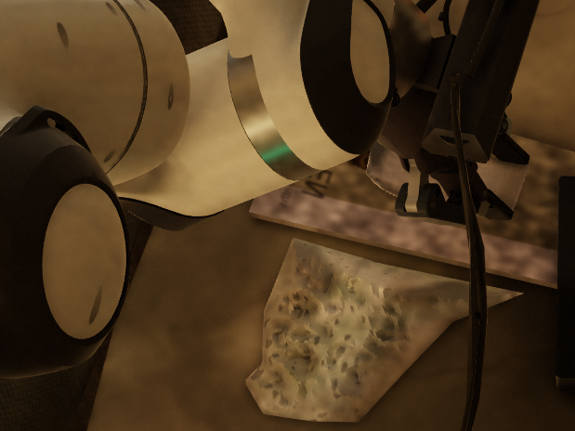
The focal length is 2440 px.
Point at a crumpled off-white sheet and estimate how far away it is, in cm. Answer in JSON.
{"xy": [344, 314], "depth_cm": 171.8}
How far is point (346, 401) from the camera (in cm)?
170.8
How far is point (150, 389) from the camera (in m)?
1.739
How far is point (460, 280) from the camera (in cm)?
174.8
